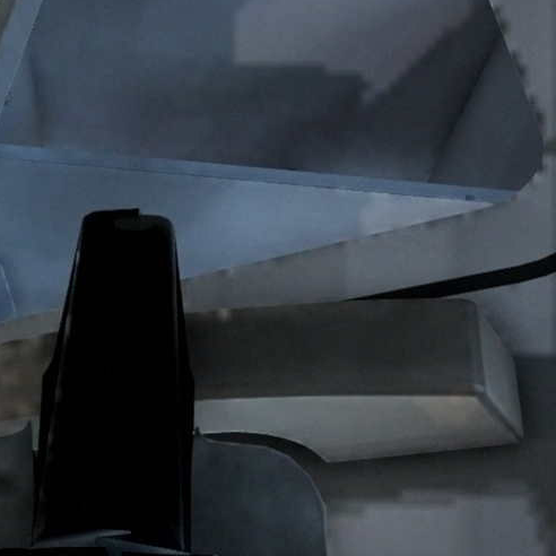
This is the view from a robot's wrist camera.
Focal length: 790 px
Query: What's the distance from the claw tips to point 455,252?
Result: 5.0 cm
Query: Distance between end-effector fingertips and point 28,28?
Result: 16.5 cm
Query: left/right distance from the fingertips to point 409,257
Result: Right 4.0 cm
